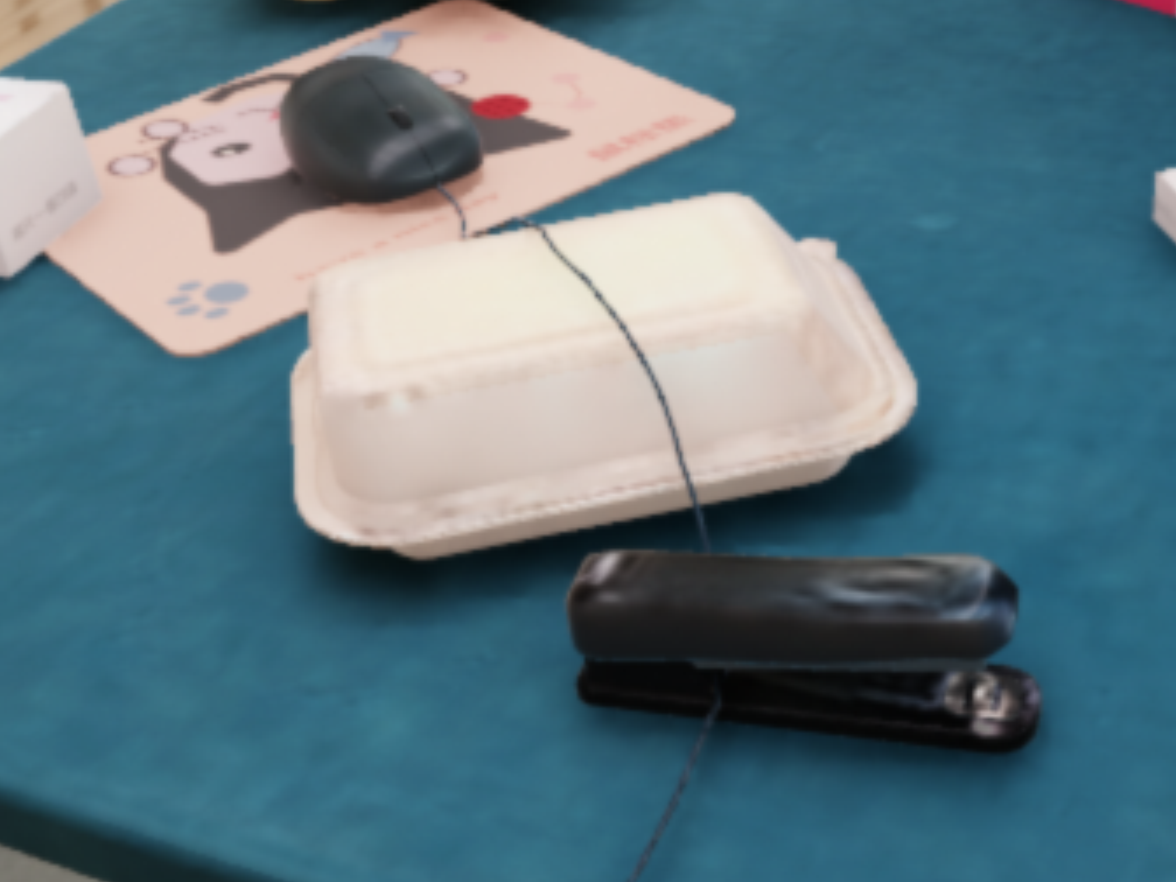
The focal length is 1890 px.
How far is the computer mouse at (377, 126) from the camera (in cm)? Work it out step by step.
Actual size ≈ 7.5 cm
Edges: (283, 150), (458, 107)
Size in pixels = sqrt((458 - 283)^2 + (150 - 107)^2) = 180 px
Depth = focal length * actual size / size in pixels = 1890 * 7.5 / 180 = 78.8 cm
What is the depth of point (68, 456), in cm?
62.2
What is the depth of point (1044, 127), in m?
0.768
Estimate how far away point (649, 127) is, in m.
0.791
